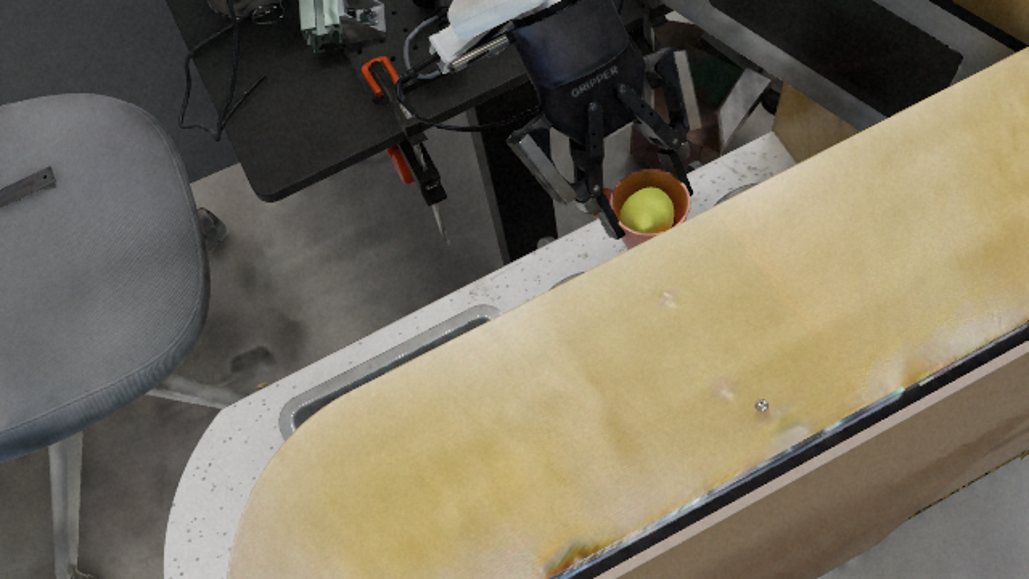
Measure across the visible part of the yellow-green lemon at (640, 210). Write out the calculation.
Physical span ≈ 3.8 cm
Edges: (620, 210), (673, 210)
Apparent span = 673 - 620 = 53 px
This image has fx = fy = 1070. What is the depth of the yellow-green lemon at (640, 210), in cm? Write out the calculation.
Distance = focal length · physical span / apparent span = 1070 · 3.8 / 53 = 76.7 cm
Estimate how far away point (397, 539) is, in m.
0.59
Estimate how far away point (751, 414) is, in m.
0.61
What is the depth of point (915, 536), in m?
1.52
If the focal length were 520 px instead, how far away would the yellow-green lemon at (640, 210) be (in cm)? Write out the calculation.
Distance = focal length · physical span / apparent span = 520 · 3.8 / 53 = 37.3 cm
